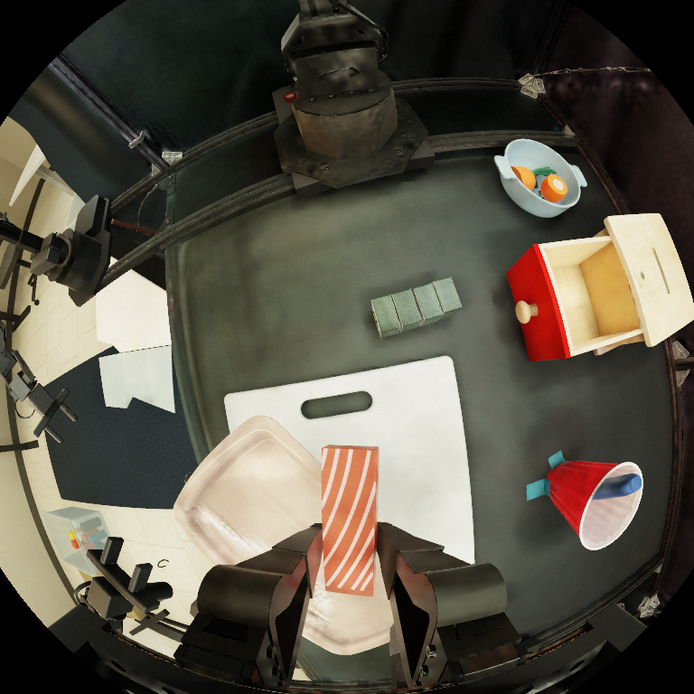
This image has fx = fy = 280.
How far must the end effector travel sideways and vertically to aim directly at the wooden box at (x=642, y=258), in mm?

right: 326, up: 195

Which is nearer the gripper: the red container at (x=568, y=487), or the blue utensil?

blue utensil

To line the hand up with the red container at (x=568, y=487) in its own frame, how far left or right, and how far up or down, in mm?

right: 238, down: 50

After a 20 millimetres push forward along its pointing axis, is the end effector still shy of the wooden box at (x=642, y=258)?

yes

